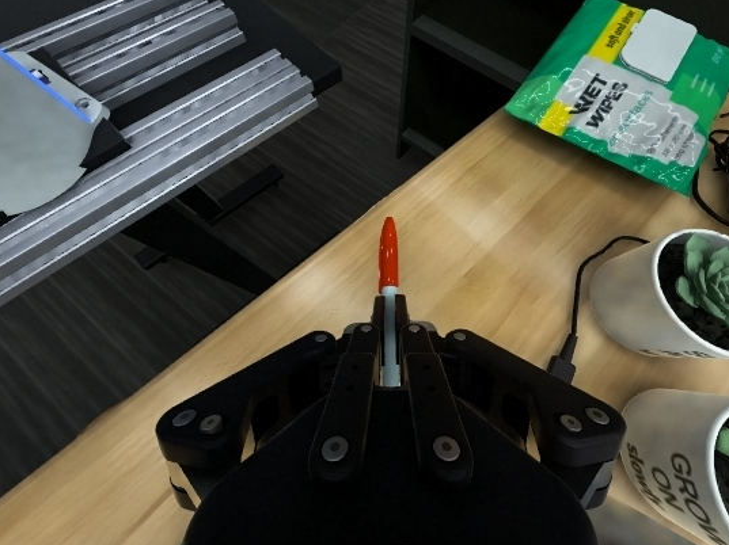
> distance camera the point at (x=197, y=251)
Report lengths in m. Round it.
It's about 0.62 meters away.
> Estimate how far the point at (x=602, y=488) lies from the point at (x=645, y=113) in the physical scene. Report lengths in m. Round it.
Roughly 0.29 meters.
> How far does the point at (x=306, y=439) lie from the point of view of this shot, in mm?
Maybe 75 millimeters.
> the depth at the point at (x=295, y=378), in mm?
115 millimeters.
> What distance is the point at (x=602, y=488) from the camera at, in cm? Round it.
Depth: 7 centimeters.
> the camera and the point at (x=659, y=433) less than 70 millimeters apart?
No.
